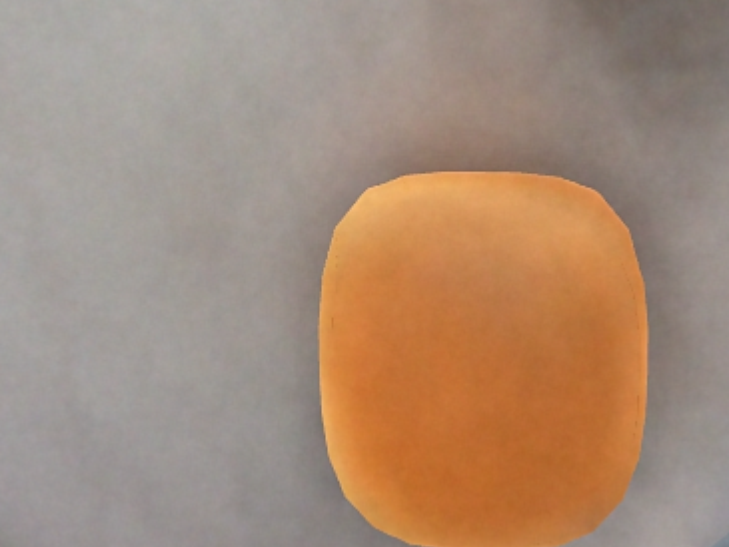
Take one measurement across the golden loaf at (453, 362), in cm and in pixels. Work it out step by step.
Actual size ≈ 4.6 cm
Edges: (320, 362), (647, 362)
Size in the image = 647 − 320 = 327 px
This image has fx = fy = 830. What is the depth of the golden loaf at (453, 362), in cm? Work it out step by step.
Depth = focal length × actual size ÷ size in the image = 830 × 4.6 ÷ 327 = 11.7 cm
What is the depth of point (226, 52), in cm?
15.4
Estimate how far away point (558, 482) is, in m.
0.114
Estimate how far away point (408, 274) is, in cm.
11.0
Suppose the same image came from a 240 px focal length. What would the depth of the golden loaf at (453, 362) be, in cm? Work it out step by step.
Depth = focal length × actual size ÷ size in the image = 240 × 4.6 ÷ 327 = 3.4 cm
